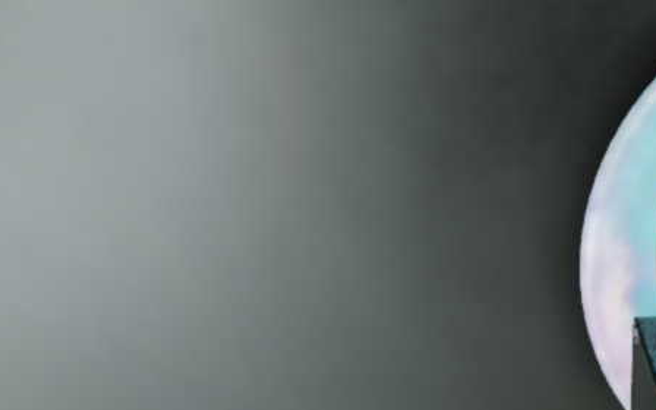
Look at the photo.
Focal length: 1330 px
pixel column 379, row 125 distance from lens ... 203 millimetres
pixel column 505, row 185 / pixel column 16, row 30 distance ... 77 millimetres
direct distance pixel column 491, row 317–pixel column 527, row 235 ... 15 millimetres
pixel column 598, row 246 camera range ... 194 millimetres
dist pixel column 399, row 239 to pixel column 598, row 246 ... 32 millimetres
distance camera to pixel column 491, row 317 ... 212 millimetres
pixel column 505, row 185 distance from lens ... 205 millimetres
